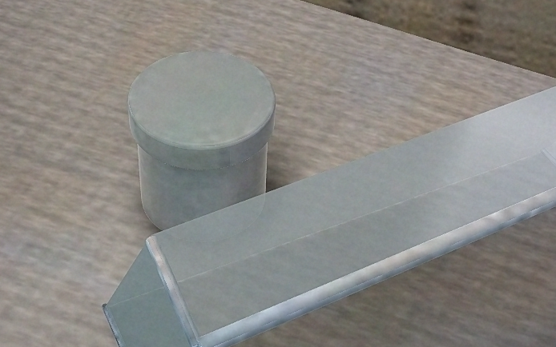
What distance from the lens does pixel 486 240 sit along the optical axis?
0.419 metres

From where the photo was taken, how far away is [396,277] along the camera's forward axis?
1.331ft

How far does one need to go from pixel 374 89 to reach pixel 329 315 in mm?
121

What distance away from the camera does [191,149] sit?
0.376m

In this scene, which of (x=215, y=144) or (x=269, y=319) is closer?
(x=269, y=319)

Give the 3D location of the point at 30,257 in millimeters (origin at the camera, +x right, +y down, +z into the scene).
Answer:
(-87, 29, 407)

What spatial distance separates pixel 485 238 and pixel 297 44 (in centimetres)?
13.0

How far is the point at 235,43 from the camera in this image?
1.625ft

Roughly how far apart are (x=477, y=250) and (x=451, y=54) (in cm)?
11.3

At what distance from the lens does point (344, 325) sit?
0.390m

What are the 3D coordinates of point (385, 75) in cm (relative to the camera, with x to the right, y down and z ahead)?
(4.6, -4.2, 48.4)

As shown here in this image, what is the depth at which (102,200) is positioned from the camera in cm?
42.7

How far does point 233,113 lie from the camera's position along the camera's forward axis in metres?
0.387

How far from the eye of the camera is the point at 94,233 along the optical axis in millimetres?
416

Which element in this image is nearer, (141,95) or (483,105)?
(141,95)

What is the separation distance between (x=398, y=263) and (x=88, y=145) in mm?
204

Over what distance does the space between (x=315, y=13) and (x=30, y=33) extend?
0.124 metres

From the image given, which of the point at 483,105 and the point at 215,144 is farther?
the point at 483,105

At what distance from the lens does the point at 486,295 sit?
1.315 feet

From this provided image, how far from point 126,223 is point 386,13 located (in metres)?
0.284

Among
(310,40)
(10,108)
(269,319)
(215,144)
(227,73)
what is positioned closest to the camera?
(269,319)

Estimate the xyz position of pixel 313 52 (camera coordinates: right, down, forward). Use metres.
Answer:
(0.015, -0.052, 0.493)

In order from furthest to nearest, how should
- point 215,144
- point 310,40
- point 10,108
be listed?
point 310,40, point 10,108, point 215,144
